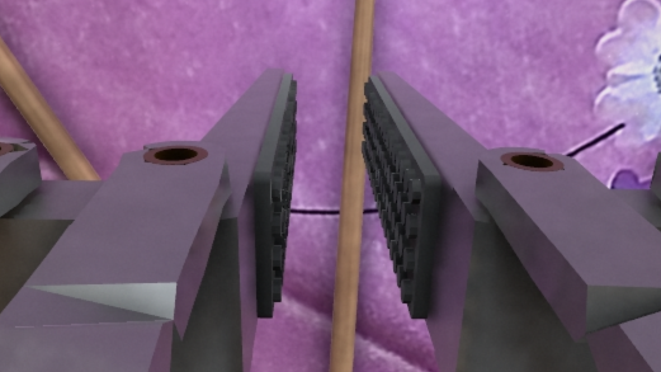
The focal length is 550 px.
> Distance of the surface at column 220, row 278 from camera < 75 mm?
Yes
> nearer the camera? the surface at column 350, row 158 or the surface at column 230, row 131
Answer in a sentence.
The surface at column 230, row 131 sits closer.
> Guess how far the surface at column 19, row 69 is from the lens. In mm, please. Tell me briefly.
Roughly 158 mm from the viewpoint.
> Estimate how far from the lens the surface at column 157, row 97 is. In mm, please. Tell me briefly.
Around 164 mm.
> What's the camera's distance to the surface at column 149, row 222, in mm? Tell me briefly.
Approximately 38 mm.
